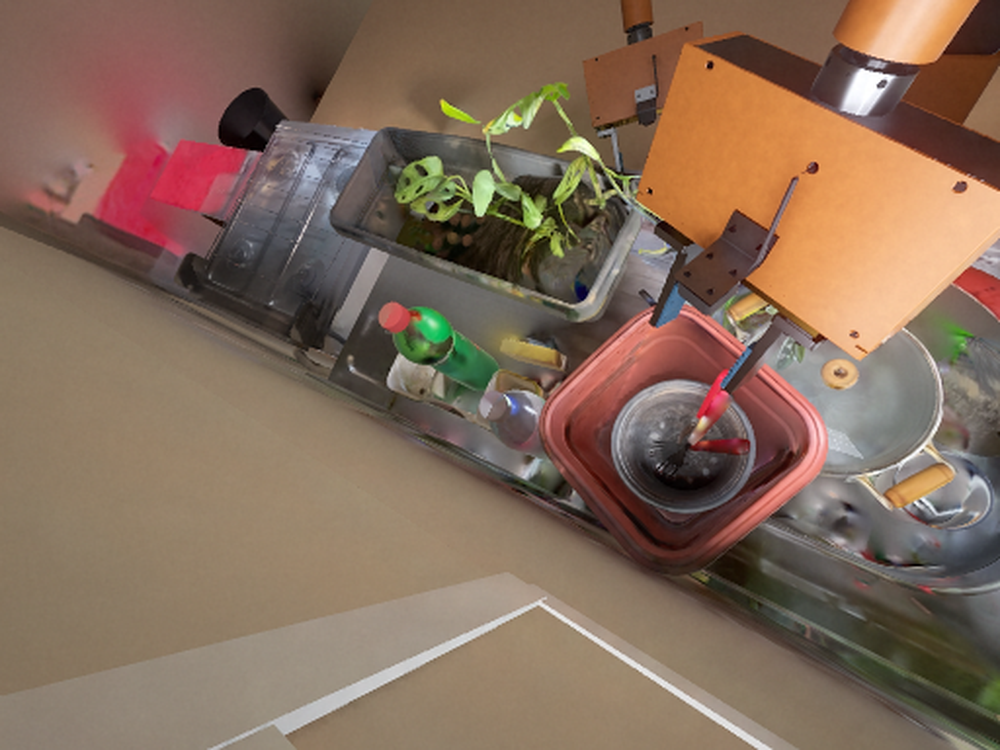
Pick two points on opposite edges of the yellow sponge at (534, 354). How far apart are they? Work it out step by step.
Physical size ≈ 10.9 cm
Endpoints: (500, 345), (569, 363)
Size in the image = sqrt((569 - 500)^2 + (363 - 345)^2) = 71 px
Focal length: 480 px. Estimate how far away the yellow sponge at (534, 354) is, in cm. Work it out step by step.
Distance = focal length * physical size / size in the image = 480 * 10.9 / 71 = 73.7 cm
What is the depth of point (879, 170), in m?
0.195
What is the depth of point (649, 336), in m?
0.543
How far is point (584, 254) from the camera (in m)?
0.637
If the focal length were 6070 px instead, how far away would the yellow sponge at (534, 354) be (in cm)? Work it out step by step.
Distance = focal length * physical size / size in the image = 6070 * 10.9 / 71 = 931.9 cm
